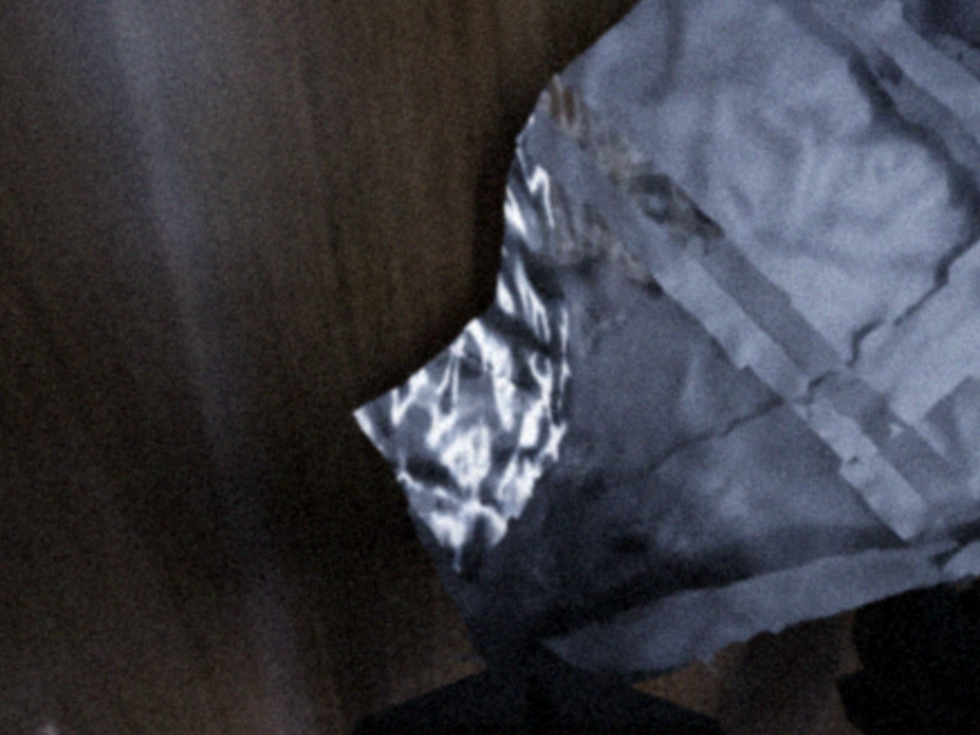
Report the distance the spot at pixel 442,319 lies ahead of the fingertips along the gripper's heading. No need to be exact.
Around 1 centimeter.
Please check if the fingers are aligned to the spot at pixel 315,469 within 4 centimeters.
No.
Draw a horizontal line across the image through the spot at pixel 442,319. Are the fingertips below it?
Yes.
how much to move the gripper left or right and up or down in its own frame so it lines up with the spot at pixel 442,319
Shift 2.2 centimeters left and 8.2 centimeters up.
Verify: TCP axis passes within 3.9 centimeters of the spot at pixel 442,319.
No.
